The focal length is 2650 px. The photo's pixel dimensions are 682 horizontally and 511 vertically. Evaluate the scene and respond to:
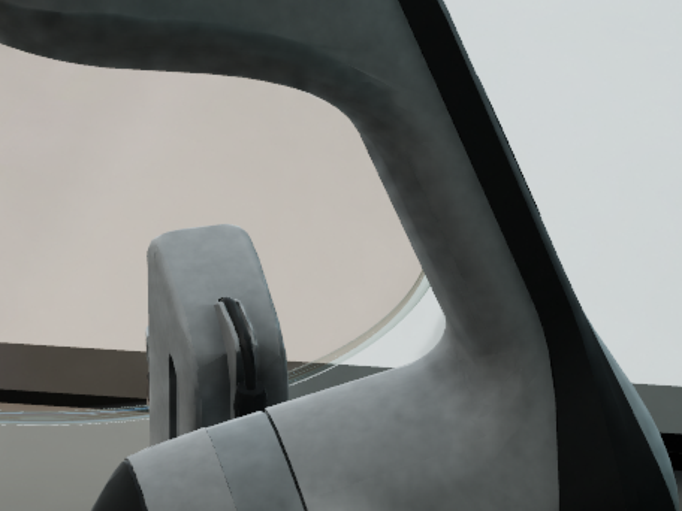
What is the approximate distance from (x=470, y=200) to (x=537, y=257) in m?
0.028

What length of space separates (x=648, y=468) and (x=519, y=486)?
41mm

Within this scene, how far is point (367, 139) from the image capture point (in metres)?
0.768

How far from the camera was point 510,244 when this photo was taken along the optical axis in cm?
76.4

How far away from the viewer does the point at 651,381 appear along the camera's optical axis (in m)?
1.084

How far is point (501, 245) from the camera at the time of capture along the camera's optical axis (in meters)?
0.764

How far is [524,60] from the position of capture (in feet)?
4.247

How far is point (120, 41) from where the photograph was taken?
28.04 inches

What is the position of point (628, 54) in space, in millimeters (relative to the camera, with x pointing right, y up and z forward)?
(141, 98, 1302)

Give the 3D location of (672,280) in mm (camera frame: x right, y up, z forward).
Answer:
(142, -11, 1144)

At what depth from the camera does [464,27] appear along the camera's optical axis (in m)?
1.319

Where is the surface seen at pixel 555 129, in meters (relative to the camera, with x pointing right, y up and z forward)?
(0.100, 0.059, 1.243)

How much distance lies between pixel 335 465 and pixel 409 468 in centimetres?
2.2

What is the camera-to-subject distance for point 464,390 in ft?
2.582

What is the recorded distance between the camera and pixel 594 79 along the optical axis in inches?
50.44

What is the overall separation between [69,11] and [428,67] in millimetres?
106
